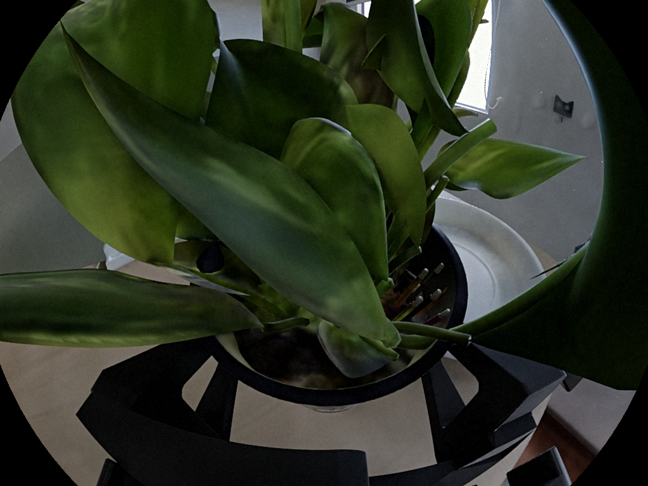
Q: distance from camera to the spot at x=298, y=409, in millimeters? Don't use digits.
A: one hundred eighty-six millimetres
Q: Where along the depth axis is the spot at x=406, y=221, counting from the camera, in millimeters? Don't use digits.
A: sixty-two millimetres
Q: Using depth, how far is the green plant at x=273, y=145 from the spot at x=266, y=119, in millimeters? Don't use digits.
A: seven millimetres
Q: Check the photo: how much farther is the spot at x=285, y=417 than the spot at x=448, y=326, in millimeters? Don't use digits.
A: one hundred twenty-four millimetres
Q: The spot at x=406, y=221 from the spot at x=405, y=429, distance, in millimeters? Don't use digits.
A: two hundred thirteen millimetres
